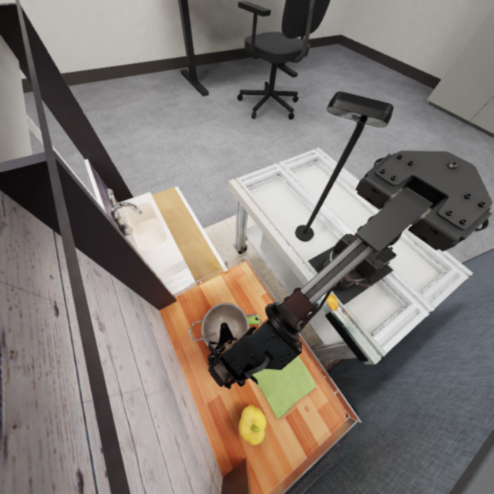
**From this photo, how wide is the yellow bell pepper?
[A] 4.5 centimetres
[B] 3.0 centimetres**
A

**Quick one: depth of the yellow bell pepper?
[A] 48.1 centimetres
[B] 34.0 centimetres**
B

